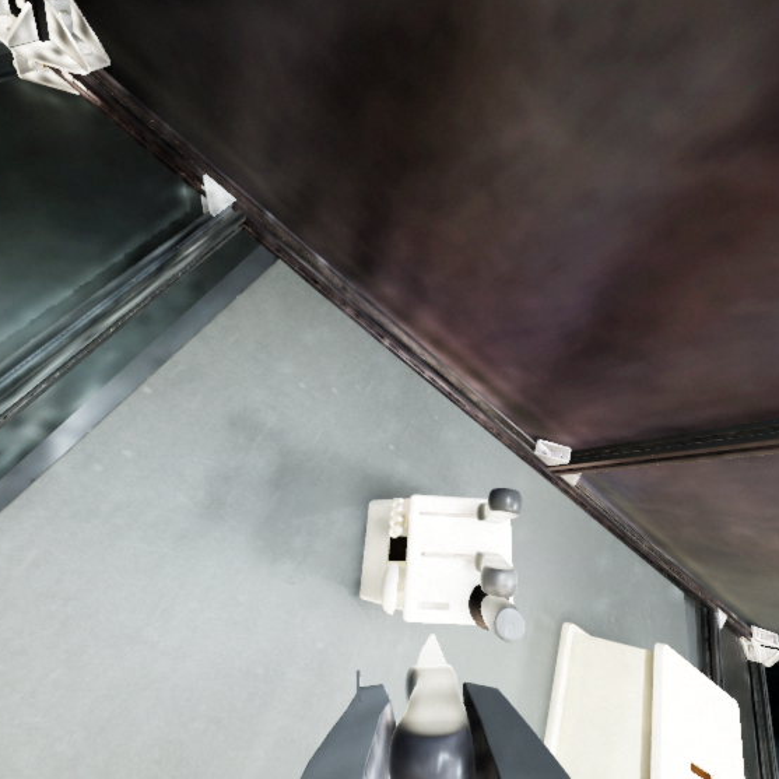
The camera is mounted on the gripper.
- How far sideways must you move the gripper to be aligned with the kitchen knife at (491, 582), in centimeters?
- 2.9 cm to the right
- how do i move the hand so it points straight at the knife at (506, 504), left/right and up/down
[centimeters]
- 3.9 cm to the right, 0.8 cm up
- How far in the gripper's pointing direction does the kitchen knife at (491, 582) lie beyond the fingertips, in centimeters?
- 7.6 cm
- Tell me how much farther the gripper must advance to line up with the knife at (506, 504). [centimeters]
- 9.2 cm
